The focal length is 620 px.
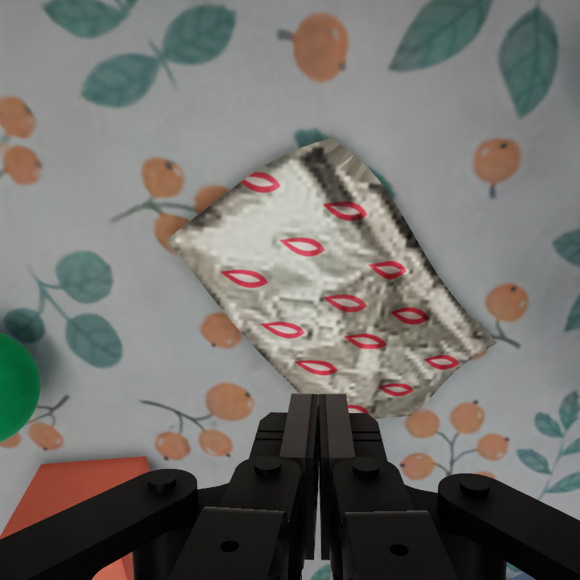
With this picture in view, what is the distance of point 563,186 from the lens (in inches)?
11.89

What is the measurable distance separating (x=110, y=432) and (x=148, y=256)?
122 millimetres

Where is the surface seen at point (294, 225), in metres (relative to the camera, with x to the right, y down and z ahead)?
(0.002, -0.032, 0.309)

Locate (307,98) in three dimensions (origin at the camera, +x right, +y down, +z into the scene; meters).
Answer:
(0.008, -0.089, 0.288)

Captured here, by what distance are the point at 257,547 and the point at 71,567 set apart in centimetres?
2.8

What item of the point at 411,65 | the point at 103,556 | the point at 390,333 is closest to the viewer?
the point at 103,556

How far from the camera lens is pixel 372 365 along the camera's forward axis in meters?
0.339

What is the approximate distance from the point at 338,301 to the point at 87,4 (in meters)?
0.181

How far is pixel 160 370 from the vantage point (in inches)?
14.02

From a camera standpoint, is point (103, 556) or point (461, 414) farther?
point (461, 414)

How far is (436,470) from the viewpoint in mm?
382

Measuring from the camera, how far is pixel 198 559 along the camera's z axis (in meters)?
0.079

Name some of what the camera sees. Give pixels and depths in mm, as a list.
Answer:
- silver foil packet (318, 302): 324 mm

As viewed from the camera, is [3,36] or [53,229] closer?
[3,36]

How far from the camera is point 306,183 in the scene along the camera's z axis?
30.1cm

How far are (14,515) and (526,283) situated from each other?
310mm

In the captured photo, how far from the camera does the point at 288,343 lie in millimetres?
337

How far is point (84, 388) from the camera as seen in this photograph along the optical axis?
1.193ft
